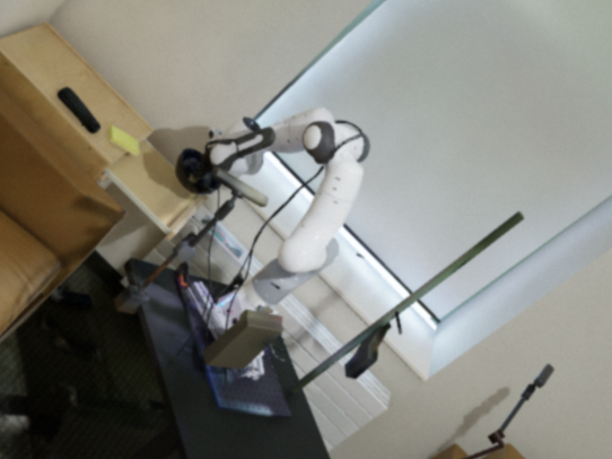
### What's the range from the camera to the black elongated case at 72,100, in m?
The black elongated case at 72,100 lies at roughly 2.94 m from the camera.

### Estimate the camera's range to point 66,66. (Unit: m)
Point 66,66 lies at roughly 3.12 m from the camera.

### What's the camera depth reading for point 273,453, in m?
From the viewpoint of this photo, point 273,453 is 2.57 m away.

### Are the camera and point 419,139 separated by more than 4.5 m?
No

